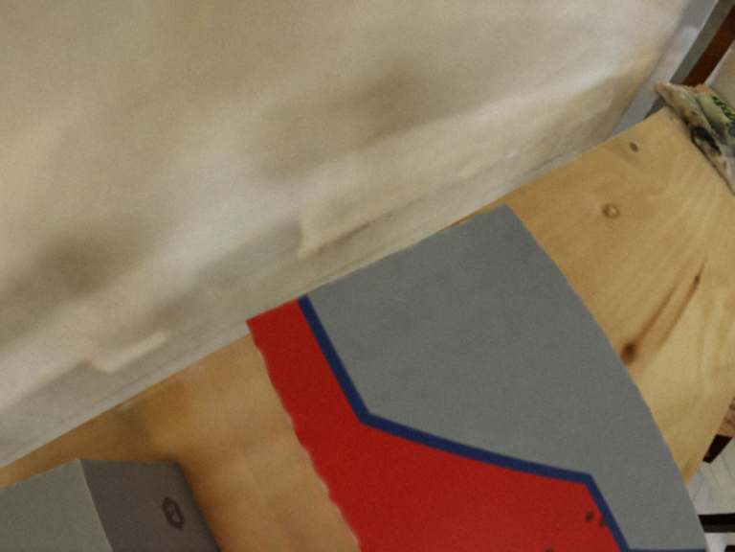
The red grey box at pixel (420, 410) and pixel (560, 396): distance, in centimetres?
Around 5.2 centimetres.

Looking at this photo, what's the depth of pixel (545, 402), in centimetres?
Around 10.3 centimetres.

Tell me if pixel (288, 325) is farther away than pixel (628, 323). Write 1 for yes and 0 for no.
0

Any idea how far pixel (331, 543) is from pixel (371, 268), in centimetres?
Around 15.7 centimetres.

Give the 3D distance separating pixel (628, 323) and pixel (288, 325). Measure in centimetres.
Around 25.4 centimetres.

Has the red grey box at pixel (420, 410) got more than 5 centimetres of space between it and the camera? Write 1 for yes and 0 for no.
1

